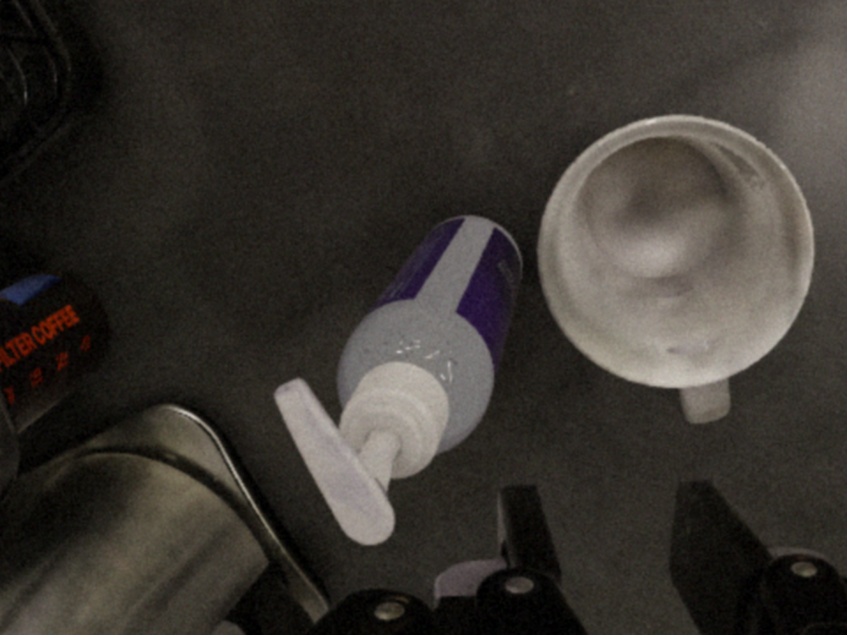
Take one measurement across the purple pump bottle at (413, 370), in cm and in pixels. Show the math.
Real size ≈ 4.6 cm
Edge pixels: (361, 320), (474, 429)
Size in the image = √((474 − 361)² + (429 − 320)²) = 157 px
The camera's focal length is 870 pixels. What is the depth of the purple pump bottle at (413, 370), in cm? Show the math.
Depth = focal length × real size / size in the image = 870 × 4.6 / 157 = 25.5 cm
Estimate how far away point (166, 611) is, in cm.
36.2
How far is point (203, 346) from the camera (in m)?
0.424
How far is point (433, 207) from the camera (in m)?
0.380
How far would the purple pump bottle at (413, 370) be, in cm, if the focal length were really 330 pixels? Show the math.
Depth = focal length × real size / size in the image = 330 × 4.6 / 157 = 9.7 cm
